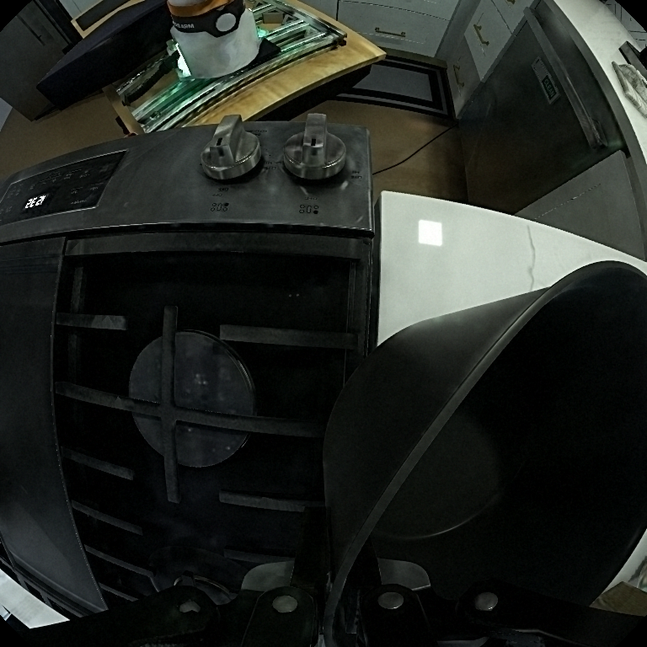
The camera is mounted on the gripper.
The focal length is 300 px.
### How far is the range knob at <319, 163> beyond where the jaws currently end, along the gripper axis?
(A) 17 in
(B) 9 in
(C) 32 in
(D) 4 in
D

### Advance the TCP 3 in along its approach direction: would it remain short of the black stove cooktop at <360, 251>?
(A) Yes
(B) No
A

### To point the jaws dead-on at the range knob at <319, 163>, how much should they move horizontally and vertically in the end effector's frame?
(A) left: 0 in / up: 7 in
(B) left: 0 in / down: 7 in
A

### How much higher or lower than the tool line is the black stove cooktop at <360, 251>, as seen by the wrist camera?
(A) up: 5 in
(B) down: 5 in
A

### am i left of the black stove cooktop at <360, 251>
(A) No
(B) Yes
B

